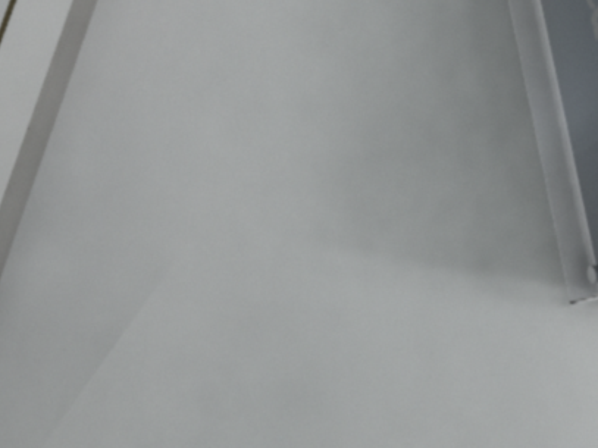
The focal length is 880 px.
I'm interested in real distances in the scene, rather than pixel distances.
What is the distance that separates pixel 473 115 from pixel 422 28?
0.035 m

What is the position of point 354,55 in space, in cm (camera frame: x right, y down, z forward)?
(1.9, -5.8, 30.6)

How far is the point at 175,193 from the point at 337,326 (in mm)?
68

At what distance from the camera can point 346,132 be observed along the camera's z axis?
299 millimetres

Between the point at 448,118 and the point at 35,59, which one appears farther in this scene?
the point at 448,118

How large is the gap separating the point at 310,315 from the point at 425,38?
0.105 meters

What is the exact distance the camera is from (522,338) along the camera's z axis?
292 mm

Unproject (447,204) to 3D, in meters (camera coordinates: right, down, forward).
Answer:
(0.050, -0.006, 0.298)

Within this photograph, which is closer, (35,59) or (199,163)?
(35,59)

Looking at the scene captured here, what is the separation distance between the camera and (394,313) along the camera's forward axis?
289 mm

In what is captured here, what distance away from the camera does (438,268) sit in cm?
29.4

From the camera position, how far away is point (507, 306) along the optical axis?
0.294 m

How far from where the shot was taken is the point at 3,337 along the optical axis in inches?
10.74

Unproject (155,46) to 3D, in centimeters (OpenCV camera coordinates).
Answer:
(-4.8, -6.0, 29.8)

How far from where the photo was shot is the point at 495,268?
296mm

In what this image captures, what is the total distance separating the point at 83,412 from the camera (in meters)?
0.271

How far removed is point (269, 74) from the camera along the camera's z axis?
0.986 feet

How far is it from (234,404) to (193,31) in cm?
12.5

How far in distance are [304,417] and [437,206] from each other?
0.083m

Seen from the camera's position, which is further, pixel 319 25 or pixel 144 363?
pixel 319 25

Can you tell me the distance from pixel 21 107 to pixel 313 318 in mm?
111
